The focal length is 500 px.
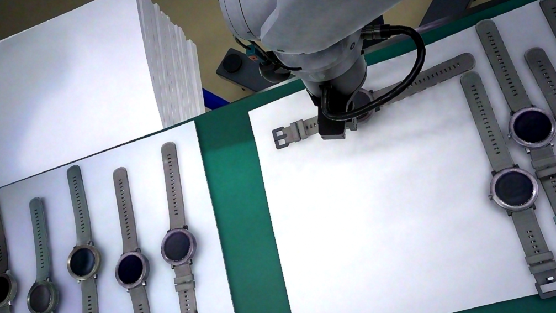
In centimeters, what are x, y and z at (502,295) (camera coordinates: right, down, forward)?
(23.0, 14.2, 51.4)

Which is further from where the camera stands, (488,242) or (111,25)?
(111,25)

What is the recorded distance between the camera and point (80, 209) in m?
0.707

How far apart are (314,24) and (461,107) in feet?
1.057

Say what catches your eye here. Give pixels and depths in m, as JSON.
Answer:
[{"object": "grey watch", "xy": [530, 126], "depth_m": 0.539}]

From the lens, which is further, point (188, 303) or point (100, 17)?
point (100, 17)

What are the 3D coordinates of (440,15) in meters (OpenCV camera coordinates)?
(0.417, -0.362, 1.290)

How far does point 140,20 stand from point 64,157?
0.870 ft

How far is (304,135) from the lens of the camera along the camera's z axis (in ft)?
2.058

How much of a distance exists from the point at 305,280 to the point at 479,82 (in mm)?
304

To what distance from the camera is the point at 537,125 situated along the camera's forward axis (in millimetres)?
537

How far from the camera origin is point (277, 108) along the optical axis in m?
0.658

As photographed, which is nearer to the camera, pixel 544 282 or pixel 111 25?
pixel 544 282

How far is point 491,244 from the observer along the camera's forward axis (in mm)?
531

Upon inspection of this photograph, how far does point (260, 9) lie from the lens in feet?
1.177

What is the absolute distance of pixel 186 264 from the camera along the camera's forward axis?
0.627 meters

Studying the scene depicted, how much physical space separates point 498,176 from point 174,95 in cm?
58.7

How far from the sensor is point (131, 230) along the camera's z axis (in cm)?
67.1
